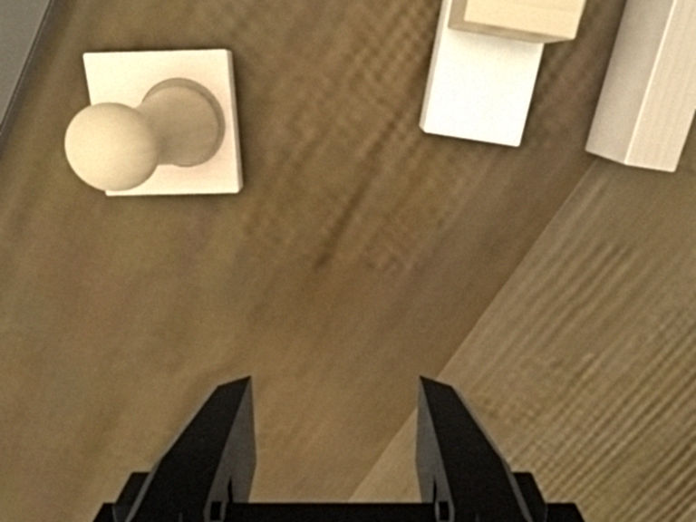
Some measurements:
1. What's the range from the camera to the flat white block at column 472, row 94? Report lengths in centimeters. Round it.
Roughly 17cm.
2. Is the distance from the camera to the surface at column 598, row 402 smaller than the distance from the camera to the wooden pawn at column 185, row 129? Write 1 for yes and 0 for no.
0
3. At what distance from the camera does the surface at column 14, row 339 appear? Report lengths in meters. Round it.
The camera is 0.22m from the surface at column 14, row 339.
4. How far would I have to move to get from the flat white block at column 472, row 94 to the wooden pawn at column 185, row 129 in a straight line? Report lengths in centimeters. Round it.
It's about 8cm.
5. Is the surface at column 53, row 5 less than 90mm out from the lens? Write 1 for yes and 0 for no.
0
